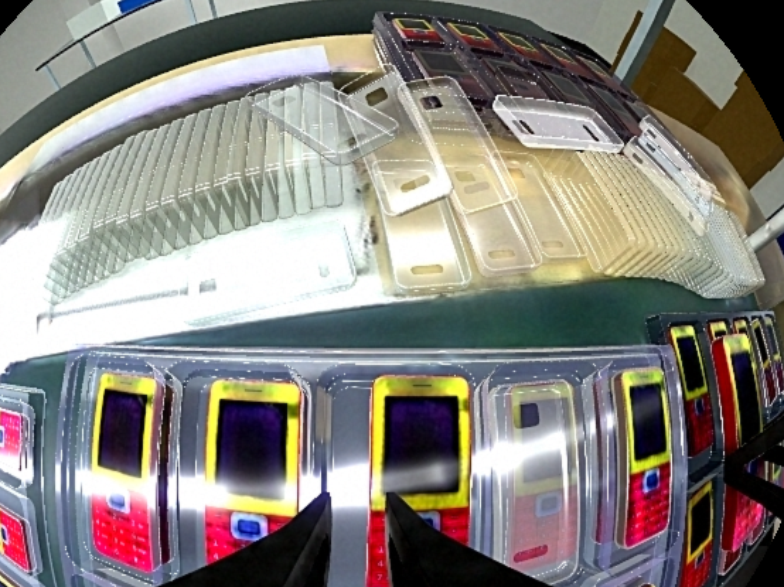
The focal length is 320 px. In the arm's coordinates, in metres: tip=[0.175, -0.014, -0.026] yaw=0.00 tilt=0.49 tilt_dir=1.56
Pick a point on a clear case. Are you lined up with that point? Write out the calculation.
Clear case: pixel (268, 279)
Where the gripper would land: (358, 483)
Offset right in the image ≈ -0.063 m
Offset up in the image ≈ 0.129 m
Image right, in the arm's axes = (cos(yaw), sin(yaw)) = (cos(0.00), sin(0.00)) = (1.000, 0.000)
Image up, in the arm's axes = (-sin(yaw), cos(yaw)) = (0.000, 1.000)
Move = offset right × image right + offset up × image up = -0.063 × (1.000, 0.000) + 0.129 × (0.000, 1.000) = (-0.063, 0.129) m
New position = tip + move = (0.175, -0.014) + (-0.063, 0.129) = (0.112, 0.115) m
Distance to move = √((-0.063)² + 0.129²) = 0.144 m
Lined up (within 0.02 m)? 0.144 ≥ 0.02, so no
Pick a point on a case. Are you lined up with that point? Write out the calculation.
Case: pixel (47, 243)
Where the gripper would land: (358, 483)
Offset right in the image ≈ -0.259 m
Offset up in the image ≈ 0.148 m
Image right, in the arm's axes = (cos(yaw), sin(yaw)) = (cos(0.00), sin(0.00)) = (1.000, 0.000)
Image up, in the arm's axes = (-sin(yaw), cos(yaw)) = (0.000, 1.000)
Move = offset right × image right + offset up × image up = -0.259 × (1.000, 0.000) + 0.148 × (0.000, 1.000) = (-0.259, 0.148) m
New position = tip + move = (0.175, -0.014) + (-0.259, 0.148) = (-0.084, 0.134) m
Distance to move = √((-0.259)² + 0.148²) = 0.298 m
Lined up (within 0.02 m)? 0.298 ≥ 0.02, so no
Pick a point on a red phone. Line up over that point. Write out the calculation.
Red phone: pixel (13, 434)
Where the gripper would land: (358, 483)
Offset right in the image ≈ -0.311 m
Offset up in the image ≈ -0.014 m (measured parallel to the ground, though from here the point appears above the landing spot)
Image right, in the arm's axes = (cos(yaw), sin(yaw)) = (cos(0.00), sin(0.00)) = (1.000, 0.000)
Image up, in the arm's axes = (-sin(yaw), cos(yaw)) = (0.000, 1.000)
Move = offset right × image right + offset up × image up = -0.311 × (1.000, 0.000) + (-0.014) × (0.000, 1.000) = (-0.311, -0.014) m
New position = tip + move = (0.175, -0.014) + (-0.311, -0.014) = (-0.136, -0.028) m
Distance to move = √((-0.311)² + (-0.014)²) = 0.311 m
Already lined up (within 0.02 m)? 0.311 ≥ 0.02, so no
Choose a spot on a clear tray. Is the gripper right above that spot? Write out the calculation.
Clear tray: pixel (6, 393)
Where the gripper would land: (358, 483)
Offset right in the image ≈ -0.329 m
Offset up in the image ≈ 0.022 m
Image right, in the arm's axes = (cos(yaw), sin(yaw)) = (cos(0.00), sin(0.00)) = (1.000, 0.000)
Image up, in the arm's axes = (-sin(yaw), cos(yaw)) = (0.000, 1.000)
Move = offset right × image right + offset up × image up = -0.329 × (1.000, 0.000) + 0.022 × (0.000, 1.000) = (-0.329, 0.022) m
New position = tip + move = (0.175, -0.014) + (-0.329, 0.022) = (-0.154, 0.008) m
Distance to move = √((-0.329)² + 0.022²) = 0.330 m
Lined up (within 0.02 m)? 0.330 ≥ 0.02, so no
